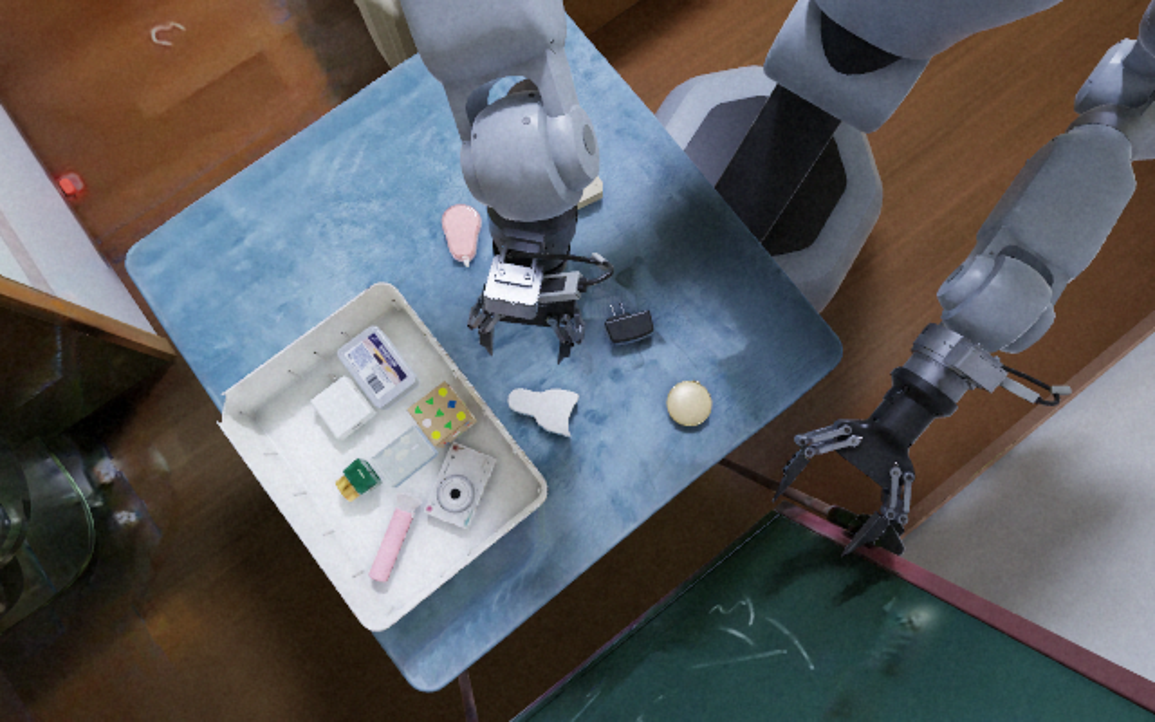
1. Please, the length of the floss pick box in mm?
Approximately 94 millimetres.
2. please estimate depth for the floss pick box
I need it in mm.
Approximately 861 millimetres.
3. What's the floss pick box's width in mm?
Approximately 61 millimetres.
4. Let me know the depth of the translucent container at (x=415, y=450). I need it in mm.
Approximately 850 millimetres.
